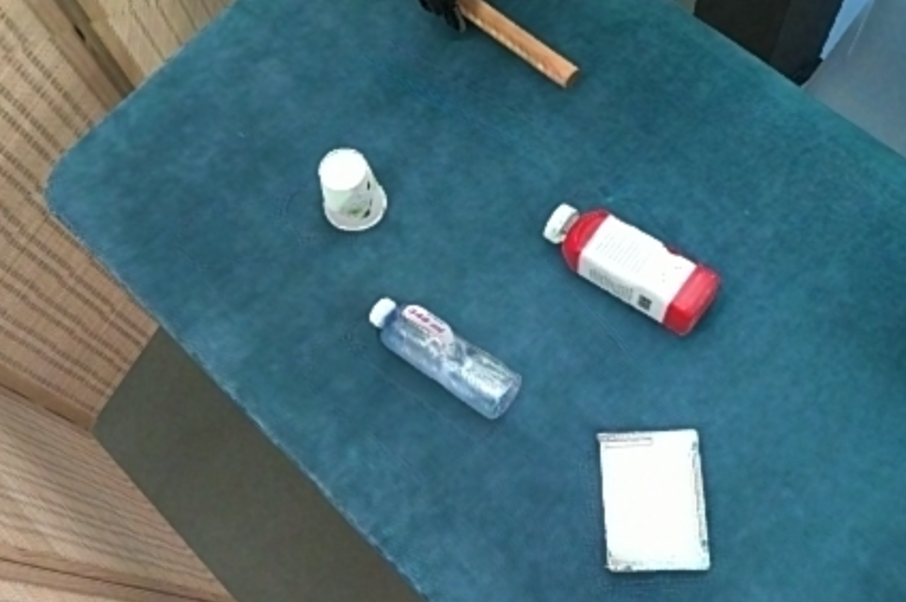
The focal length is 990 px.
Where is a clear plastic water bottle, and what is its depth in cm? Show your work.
Position in the image: (424, 353)
Edges: (384, 313), (510, 401)
Span in the image = √((510 - 384)² + (401 - 313)²) = 154 px
Real span ≈ 16.8 cm
Depth = focal length · real span / span in the image = 990 · 16.8 / 154 = 108.0 cm
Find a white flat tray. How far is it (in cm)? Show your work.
Position in the image: (672, 524)
Edges: (648, 431), (657, 569)
Span in the image = √((657 - 648)² + (569 - 431)²) = 138 px
Real span ≈ 14.3 cm
Depth = focal length · real span / span in the image = 990 · 14.3 / 138 = 102.6 cm
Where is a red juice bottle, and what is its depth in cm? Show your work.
Position in the image: (595, 255)
Edges: (562, 222), (706, 309)
Span in the image = √((706 - 562)² + (309 - 222)²) = 168 px
Real span ≈ 18.0 cm
Depth = focal length · real span / span in the image = 990 · 18.0 / 168 = 106.1 cm
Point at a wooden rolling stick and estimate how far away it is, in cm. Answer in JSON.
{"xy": [543, 54], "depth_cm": 116.9}
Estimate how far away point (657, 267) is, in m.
1.033
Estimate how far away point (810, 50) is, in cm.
144.8
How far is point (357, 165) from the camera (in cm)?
111.4
